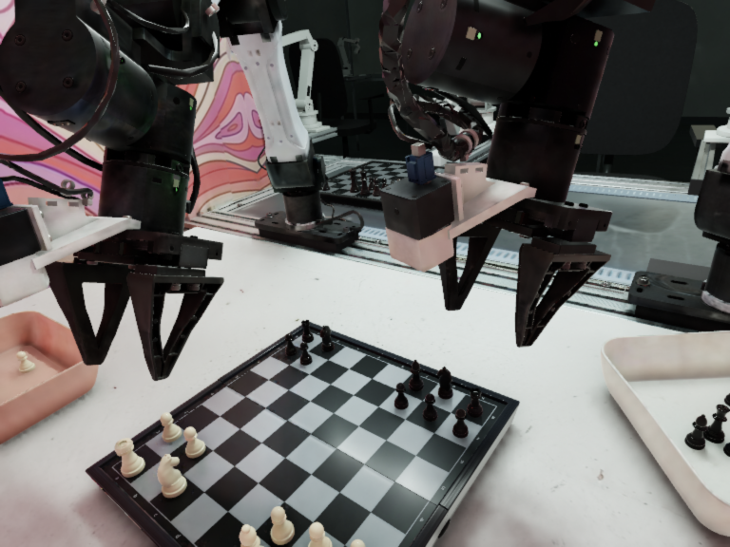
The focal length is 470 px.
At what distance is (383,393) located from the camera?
412mm

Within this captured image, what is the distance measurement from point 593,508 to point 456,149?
0.262 metres

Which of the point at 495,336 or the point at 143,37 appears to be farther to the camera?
the point at 495,336

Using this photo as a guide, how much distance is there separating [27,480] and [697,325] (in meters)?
0.656

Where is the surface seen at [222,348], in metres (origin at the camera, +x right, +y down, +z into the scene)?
(-0.162, 0.086, 0.532)

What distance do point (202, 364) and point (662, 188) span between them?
910 millimetres

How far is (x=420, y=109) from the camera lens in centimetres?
23.4

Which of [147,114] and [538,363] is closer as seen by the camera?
[147,114]

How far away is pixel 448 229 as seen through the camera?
0.265 metres

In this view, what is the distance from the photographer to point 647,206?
2.765 ft

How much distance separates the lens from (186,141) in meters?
0.337

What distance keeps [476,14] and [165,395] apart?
0.427 metres

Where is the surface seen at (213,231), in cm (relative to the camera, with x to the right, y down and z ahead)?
(-29.0, -8.1, 89.2)

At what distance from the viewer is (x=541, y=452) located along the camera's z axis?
1.207 ft

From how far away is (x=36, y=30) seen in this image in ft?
0.802

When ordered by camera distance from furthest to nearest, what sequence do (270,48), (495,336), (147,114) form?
1. (270,48)
2. (495,336)
3. (147,114)

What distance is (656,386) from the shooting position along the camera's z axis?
41.9 centimetres

